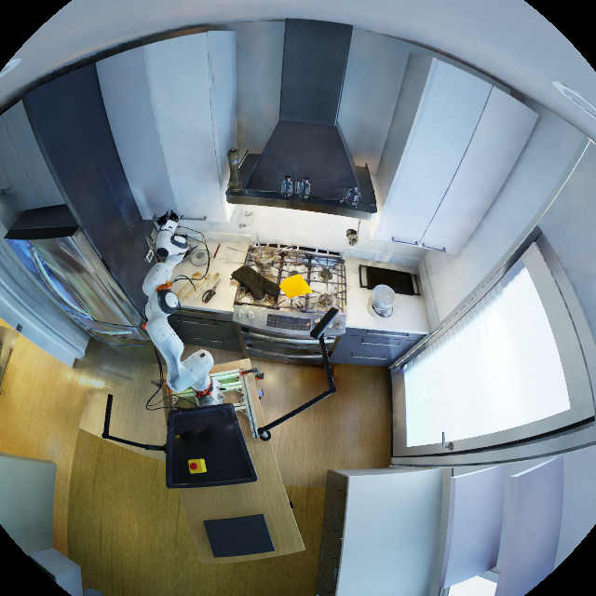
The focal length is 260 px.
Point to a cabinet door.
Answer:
[179, 67]

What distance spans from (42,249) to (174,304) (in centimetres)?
96.0

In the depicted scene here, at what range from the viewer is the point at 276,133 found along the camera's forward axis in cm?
104.3

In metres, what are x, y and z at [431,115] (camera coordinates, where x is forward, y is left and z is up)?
(0.812, -0.578, 0.791)

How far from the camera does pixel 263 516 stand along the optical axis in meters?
0.997

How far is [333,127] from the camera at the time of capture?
1020mm

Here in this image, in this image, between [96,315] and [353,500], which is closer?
[353,500]

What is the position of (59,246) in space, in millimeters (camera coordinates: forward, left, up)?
(913, 1243, 269)

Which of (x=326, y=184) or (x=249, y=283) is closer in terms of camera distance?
(x=326, y=184)

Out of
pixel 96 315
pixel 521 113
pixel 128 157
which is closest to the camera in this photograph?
pixel 521 113

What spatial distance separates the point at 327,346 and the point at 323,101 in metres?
1.644

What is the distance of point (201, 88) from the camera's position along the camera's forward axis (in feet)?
2.601

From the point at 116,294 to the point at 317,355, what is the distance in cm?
154.7

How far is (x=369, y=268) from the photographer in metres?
1.986

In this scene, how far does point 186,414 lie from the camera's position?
45.45 inches

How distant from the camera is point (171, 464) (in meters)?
0.993

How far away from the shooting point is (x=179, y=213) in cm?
142.4

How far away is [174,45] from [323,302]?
174.4 centimetres
